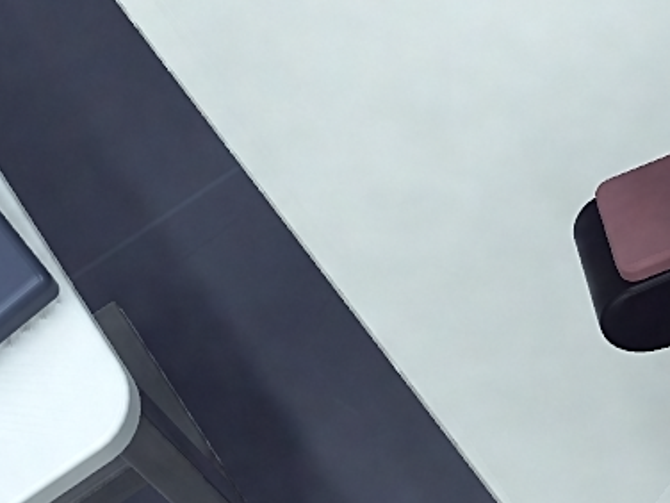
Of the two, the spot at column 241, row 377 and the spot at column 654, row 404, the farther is the spot at column 241, row 377.
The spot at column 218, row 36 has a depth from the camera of 60.8 centimetres.
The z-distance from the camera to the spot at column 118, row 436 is 63.8 centimetres.
